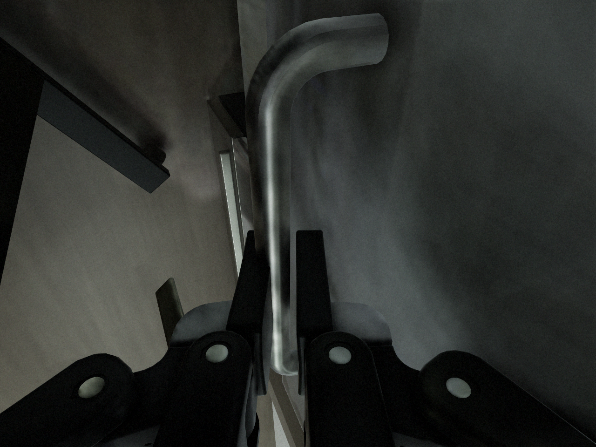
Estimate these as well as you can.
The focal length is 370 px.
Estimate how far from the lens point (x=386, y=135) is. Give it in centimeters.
8.5 centimeters
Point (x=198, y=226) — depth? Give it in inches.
38.9 inches
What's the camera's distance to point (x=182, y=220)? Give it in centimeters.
95.6 centimeters
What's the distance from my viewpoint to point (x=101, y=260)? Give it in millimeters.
928 millimeters
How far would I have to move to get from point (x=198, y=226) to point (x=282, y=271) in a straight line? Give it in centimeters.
93.4 centimeters
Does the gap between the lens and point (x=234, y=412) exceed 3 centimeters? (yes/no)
yes
